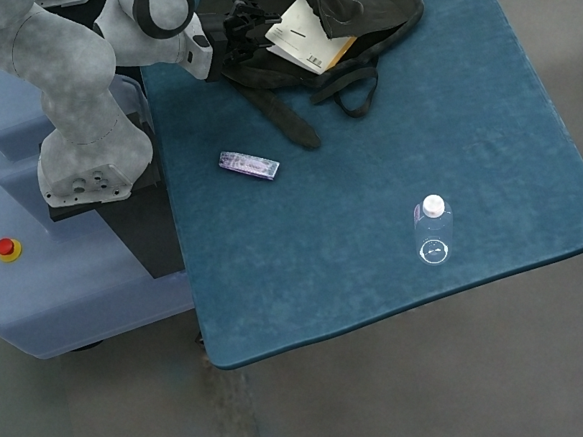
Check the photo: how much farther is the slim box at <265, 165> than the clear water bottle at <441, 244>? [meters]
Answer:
It's 0.20 metres deeper.
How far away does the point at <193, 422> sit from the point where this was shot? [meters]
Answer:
I'd estimate 2.08 metres.
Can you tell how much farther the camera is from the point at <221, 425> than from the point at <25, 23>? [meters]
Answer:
About 0.89 metres.
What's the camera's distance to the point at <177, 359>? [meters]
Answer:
Its depth is about 2.16 metres.
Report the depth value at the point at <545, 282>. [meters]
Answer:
2.09 metres from the camera.
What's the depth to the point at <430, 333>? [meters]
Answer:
Depth: 2.08 metres.
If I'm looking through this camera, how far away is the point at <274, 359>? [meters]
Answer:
2.12 metres from the camera.
